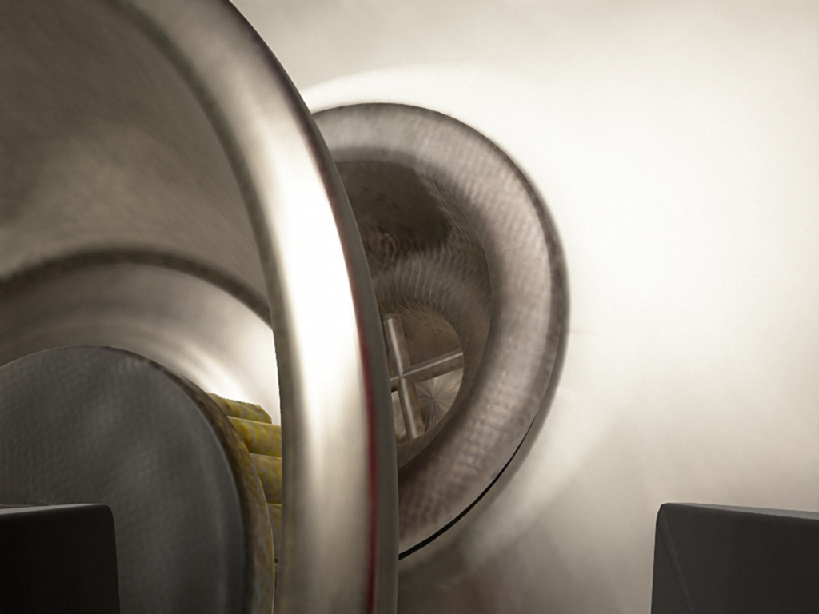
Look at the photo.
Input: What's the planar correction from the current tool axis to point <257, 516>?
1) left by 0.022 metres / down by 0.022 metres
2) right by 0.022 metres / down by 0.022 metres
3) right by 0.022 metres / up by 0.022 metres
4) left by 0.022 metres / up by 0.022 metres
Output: 1)
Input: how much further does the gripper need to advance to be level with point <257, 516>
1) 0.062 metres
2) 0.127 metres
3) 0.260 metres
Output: 1)
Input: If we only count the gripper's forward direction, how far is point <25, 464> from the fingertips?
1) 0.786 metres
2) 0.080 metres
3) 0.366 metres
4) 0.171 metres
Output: 2)
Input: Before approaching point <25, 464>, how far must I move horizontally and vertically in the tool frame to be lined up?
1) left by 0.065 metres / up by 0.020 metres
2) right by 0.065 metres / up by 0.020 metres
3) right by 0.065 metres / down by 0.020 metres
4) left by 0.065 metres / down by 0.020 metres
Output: 4)
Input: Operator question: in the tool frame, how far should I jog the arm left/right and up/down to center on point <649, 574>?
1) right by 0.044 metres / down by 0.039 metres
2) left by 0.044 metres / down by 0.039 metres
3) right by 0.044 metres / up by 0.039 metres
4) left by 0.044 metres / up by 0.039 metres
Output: 1)
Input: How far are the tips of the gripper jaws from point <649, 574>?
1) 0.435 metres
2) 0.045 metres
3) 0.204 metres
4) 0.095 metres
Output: 4)
